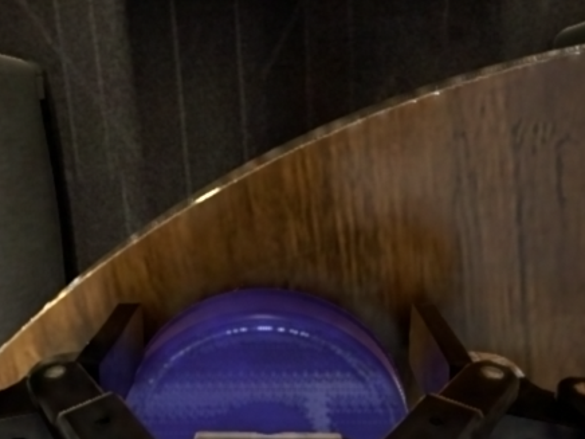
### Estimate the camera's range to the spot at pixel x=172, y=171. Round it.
Approximately 123 centimetres

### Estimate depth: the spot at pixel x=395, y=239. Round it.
Approximately 16 centimetres

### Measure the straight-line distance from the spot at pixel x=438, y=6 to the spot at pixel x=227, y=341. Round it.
Approximately 117 centimetres

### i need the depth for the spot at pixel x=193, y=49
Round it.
Approximately 115 centimetres

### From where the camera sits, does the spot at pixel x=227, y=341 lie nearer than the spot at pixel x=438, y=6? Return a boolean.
True

